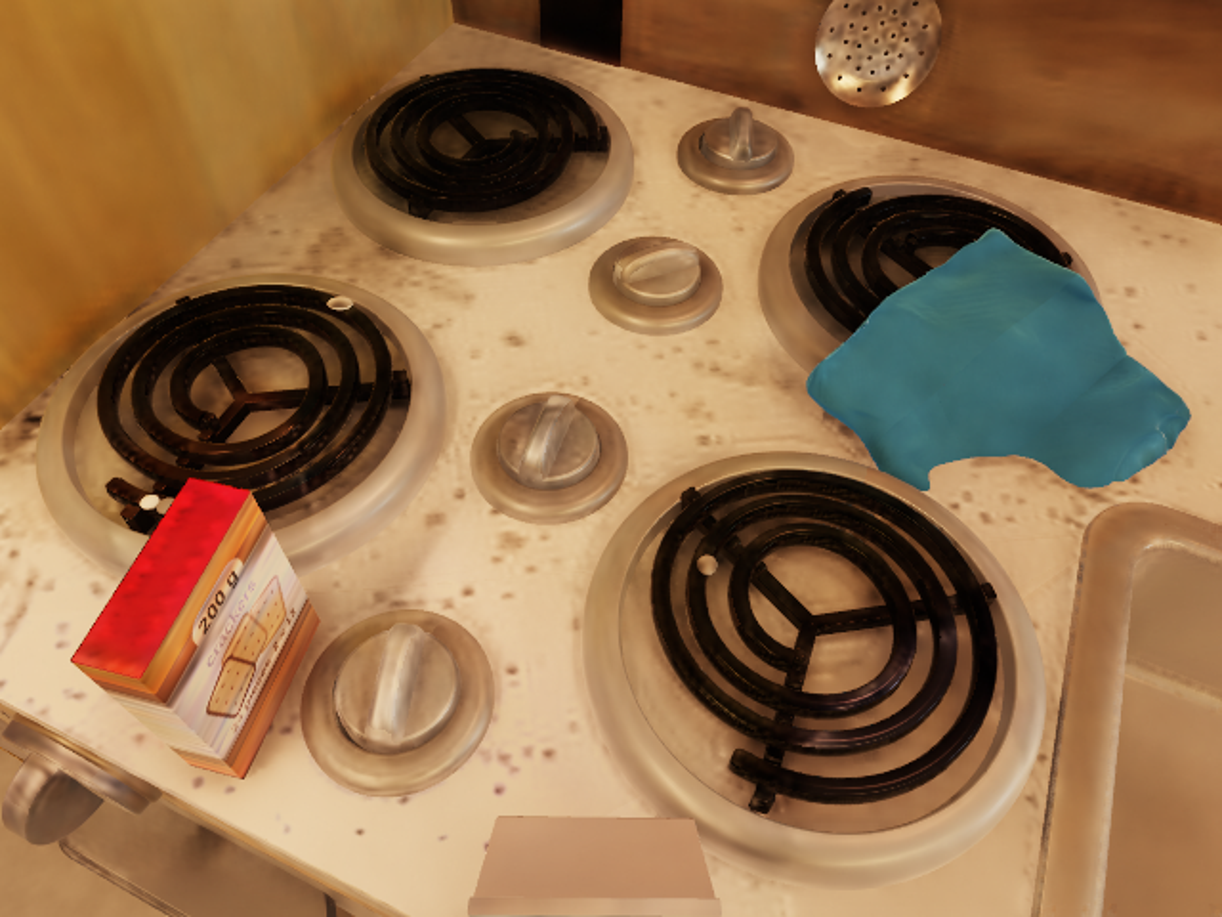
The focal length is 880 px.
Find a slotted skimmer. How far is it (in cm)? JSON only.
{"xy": [867, 92], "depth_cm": 39.1}
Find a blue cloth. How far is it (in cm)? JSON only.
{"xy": [921, 363], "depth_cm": 30.5}
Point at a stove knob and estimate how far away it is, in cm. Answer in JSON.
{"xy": [382, 681], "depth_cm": 23.5}
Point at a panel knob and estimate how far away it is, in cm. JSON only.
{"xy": [46, 810], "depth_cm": 28.1}
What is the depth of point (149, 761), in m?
0.24
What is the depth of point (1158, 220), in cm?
39.1
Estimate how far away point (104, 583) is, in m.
0.27
